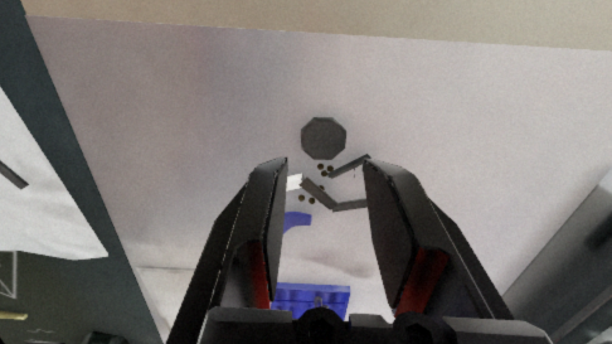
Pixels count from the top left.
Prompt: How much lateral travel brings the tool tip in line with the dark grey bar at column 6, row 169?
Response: 6.6 inches to the left

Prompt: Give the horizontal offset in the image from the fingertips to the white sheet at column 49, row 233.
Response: 6.8 inches to the left

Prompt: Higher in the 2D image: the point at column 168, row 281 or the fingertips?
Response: the fingertips

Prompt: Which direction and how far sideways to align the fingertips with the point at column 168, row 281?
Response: 4.1 inches to the left

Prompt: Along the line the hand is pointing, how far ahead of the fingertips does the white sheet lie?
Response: 0.8 inches

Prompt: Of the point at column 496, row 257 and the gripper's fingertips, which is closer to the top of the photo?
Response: the gripper's fingertips

